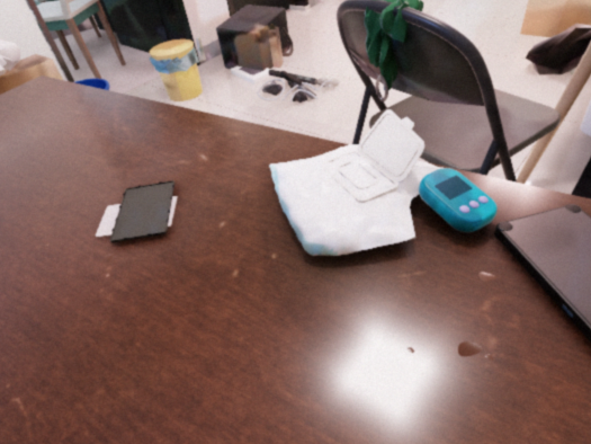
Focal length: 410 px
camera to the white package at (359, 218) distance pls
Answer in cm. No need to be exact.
39 centimetres
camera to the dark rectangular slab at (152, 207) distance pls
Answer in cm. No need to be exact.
48 centimetres
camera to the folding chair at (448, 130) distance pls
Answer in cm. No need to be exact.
108 centimetres
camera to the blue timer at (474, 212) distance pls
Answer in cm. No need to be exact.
38 centimetres
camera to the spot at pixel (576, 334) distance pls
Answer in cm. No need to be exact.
30 centimetres
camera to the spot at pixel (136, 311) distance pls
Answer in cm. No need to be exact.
37 centimetres
